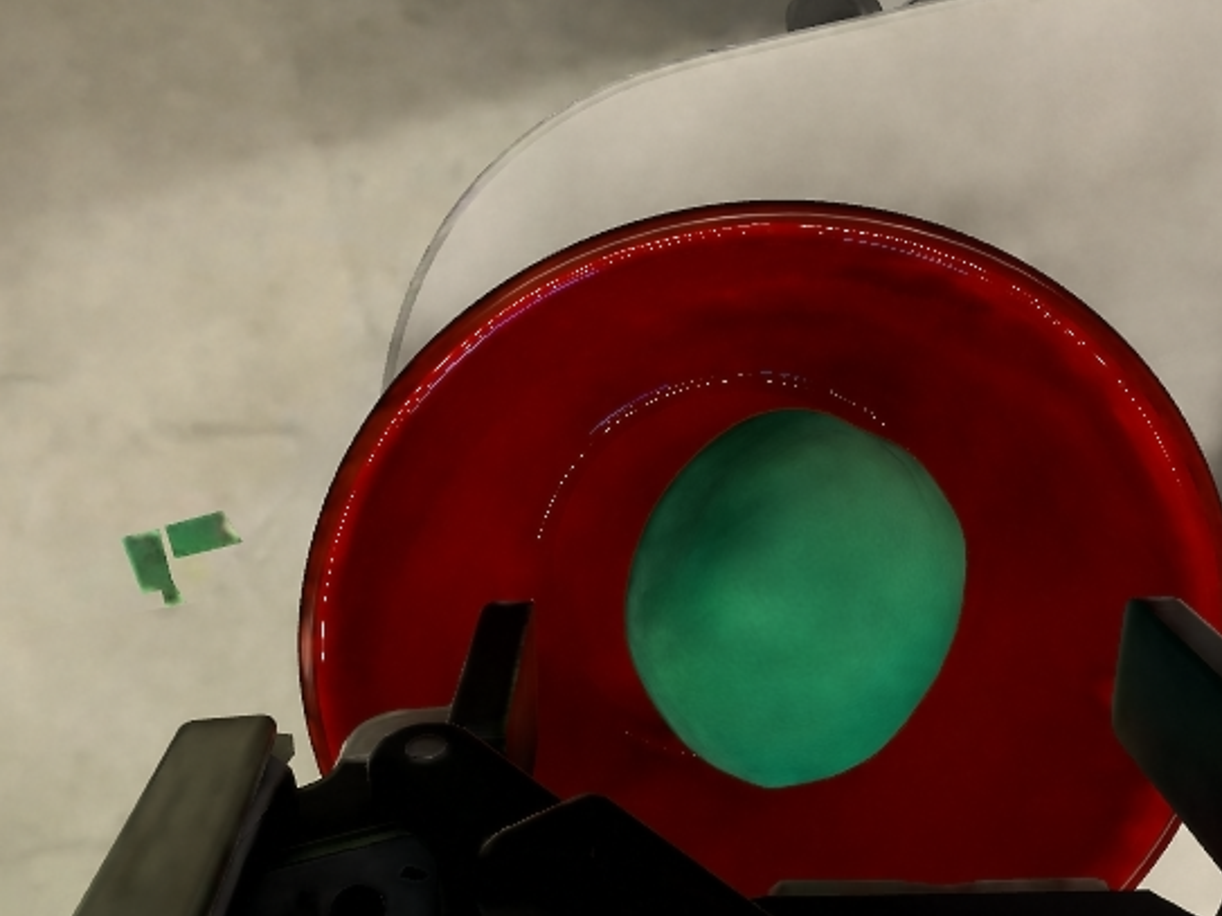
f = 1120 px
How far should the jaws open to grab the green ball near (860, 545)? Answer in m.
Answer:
0.057
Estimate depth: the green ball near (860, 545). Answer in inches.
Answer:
6.9
